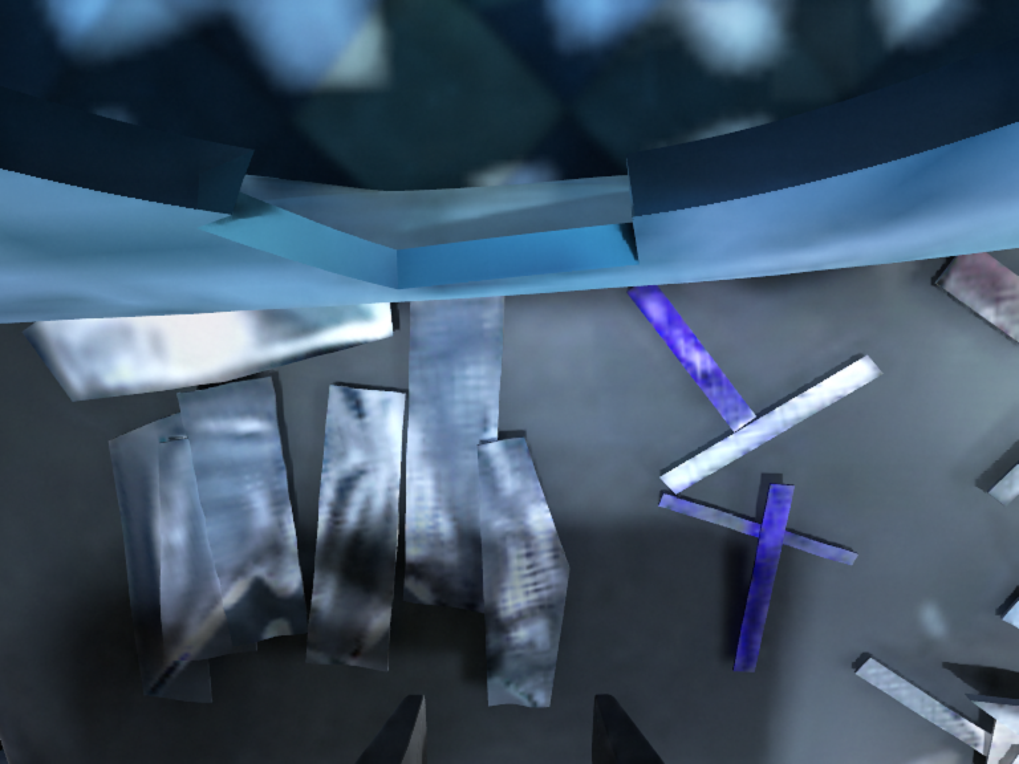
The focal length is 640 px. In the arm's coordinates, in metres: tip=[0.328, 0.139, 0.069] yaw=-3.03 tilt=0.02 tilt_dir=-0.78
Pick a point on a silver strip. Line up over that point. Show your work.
Silver strip: at (531, 606)
Spot straight below the gripper: (510, 663)
Gap right in the picture ≈ 0.004 m
Gap up in the picture ≈ 0.013 m
Picture right, in the arm's axes = (cos(yaw), sin(yaw)) = (cos(-3.03), sin(-3.03)) = (-0.994, -0.111)
Picture up, in the arm's axes = (-sin(yaw), cos(yaw)) = (0.111, -0.994)
Move = gap right × picture right + gap up × picture up = 0.004 × (-0.994, -0.111) + 0.013 × (0.111, -0.994) = (-0.003, -0.013) m
Target = tip + move = (0.328, 0.139) + (-0.003, -0.013) = (0.325, 0.126) m
Length of the move = √((-0.003)² + (-0.013)²) = 0.013 m
Lined up already (within 0.02 m)? 0.013 < 0.02, so yes
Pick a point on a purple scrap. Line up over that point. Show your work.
Purple scrap: at (689, 348)
Spot straight below the gripper: (510, 663)
Gap right in the picture ≈ 0.030 m
Gap up in the picture ≈ 0.063 m
Picture right, in the arm's axes = (cos(yaw), sin(yaw)) = (cos(-3.03), sin(-3.03)) = (-0.994, -0.111)
Picture up, in the arm's axes = (-sin(yaw), cos(yaw)) = (0.111, -0.994)
Move = gap right × picture right + gap up × picture up = 0.030 × (-0.994, -0.111) + 0.063 × (0.111, -0.994) = (-0.023, -0.066) m
Target = tip + move = (0.328, 0.139) + (-0.023, -0.066) = (0.305, 0.073) m
Length of the move = √((-0.023)² + (-0.066)²) = 0.070 m
Lined up already (within 0.02 m)? 0.070 ≥ 0.02, so no
